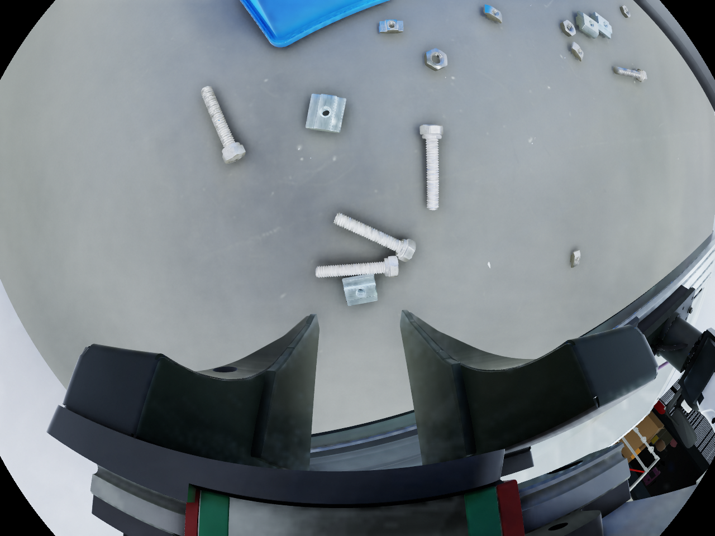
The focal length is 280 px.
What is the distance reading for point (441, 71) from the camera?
130mm

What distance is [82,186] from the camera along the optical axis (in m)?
0.132

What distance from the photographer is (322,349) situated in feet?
0.647

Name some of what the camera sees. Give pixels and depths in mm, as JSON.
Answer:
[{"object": "silver screw", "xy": [392, 262], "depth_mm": 163}, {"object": "square nut", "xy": [317, 110], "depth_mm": 130}]

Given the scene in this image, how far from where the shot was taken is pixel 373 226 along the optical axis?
6.49 inches

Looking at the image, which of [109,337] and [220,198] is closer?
[220,198]

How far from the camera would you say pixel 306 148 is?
14.4cm

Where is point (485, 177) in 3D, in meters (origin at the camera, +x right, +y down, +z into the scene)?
(0.081, -0.057, 0.157)

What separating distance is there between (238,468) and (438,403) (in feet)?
0.247

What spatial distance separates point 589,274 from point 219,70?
1.068 feet

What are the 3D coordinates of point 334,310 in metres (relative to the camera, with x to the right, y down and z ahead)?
(-0.016, 0.028, 0.185)

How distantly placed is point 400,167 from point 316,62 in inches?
3.10

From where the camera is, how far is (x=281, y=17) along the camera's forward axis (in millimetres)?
90

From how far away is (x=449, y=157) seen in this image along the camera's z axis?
0.496 feet

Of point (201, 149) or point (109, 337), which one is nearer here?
point (201, 149)

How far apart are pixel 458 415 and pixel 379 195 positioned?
126 mm

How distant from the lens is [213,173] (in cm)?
14.4

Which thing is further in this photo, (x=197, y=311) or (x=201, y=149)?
(x=197, y=311)
